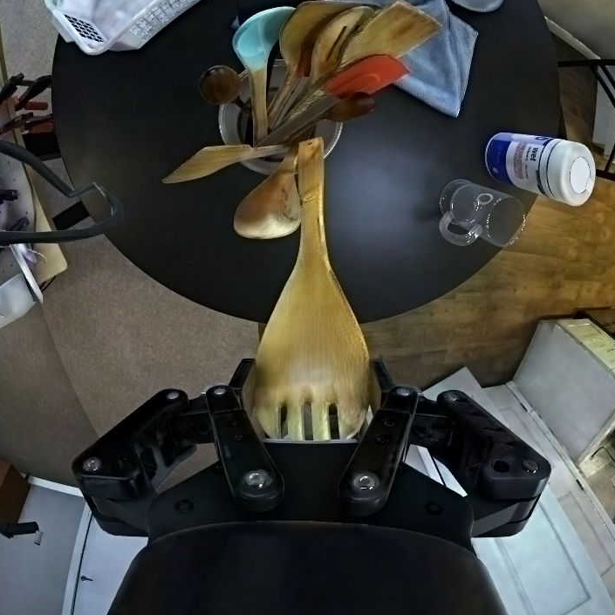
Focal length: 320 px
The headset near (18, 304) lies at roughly 18.3 inches from the camera.
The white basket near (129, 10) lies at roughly 11.7 inches from the camera.
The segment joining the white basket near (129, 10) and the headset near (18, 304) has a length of 23.6 inches.
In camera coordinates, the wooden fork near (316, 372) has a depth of 5.9 inches.
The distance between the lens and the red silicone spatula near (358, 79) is 10.5 inches.
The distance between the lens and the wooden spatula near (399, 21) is 7.1 inches.
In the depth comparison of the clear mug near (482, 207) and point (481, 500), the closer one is point (481, 500).
